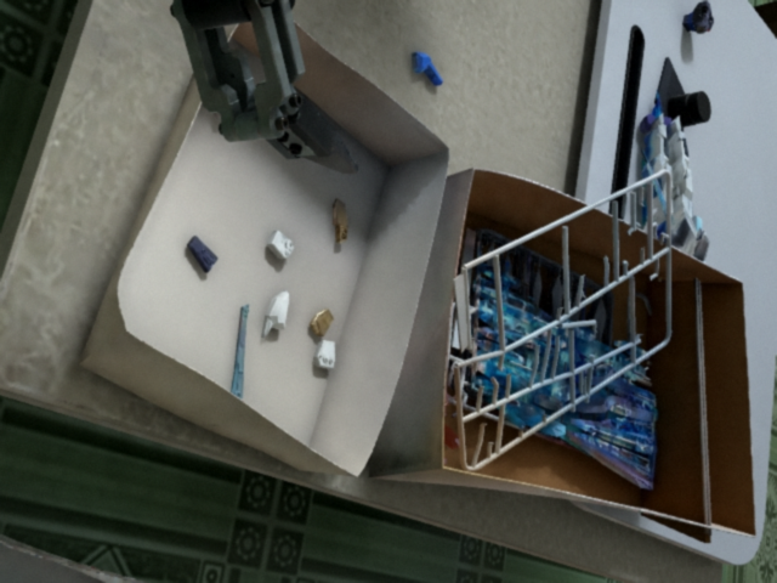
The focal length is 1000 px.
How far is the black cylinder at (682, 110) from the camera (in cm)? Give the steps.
Real span: about 3.9 cm
Edge pixels: (668, 113), (709, 105)
Span in pixels = sqrt((709 - 668)^2 + (113 - 105)^2) = 42 px
Depth = focal length * real span / span in pixels = 1000 * 3.9 / 42 = 92.9 cm
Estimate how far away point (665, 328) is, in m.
0.803
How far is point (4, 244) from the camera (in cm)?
48.6
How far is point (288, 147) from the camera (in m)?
0.398
